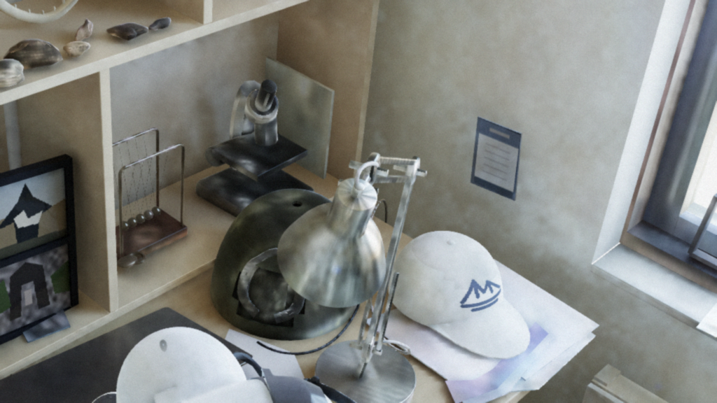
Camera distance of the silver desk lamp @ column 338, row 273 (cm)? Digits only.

134

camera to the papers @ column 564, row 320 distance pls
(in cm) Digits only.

191

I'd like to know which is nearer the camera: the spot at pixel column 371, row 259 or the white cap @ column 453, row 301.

spot at pixel column 371, row 259

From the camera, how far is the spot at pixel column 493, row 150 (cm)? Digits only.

209

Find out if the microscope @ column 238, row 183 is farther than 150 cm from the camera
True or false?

True.

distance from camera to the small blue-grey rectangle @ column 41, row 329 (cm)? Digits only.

173

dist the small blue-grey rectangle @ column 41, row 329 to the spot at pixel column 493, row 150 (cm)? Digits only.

91

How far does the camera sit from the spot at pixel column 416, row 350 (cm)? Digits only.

180

